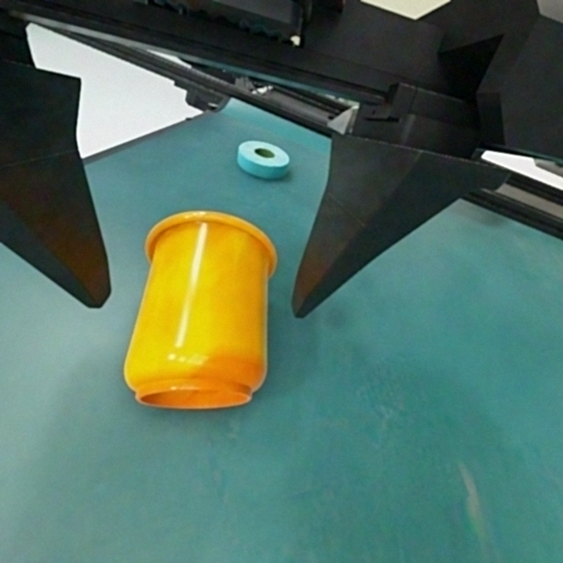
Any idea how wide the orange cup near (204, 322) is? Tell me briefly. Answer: The breadth of the orange cup near (204, 322) is about 4.4 cm.
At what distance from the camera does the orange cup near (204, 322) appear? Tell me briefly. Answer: From the lens, the orange cup near (204, 322) is about 7.8 cm away.
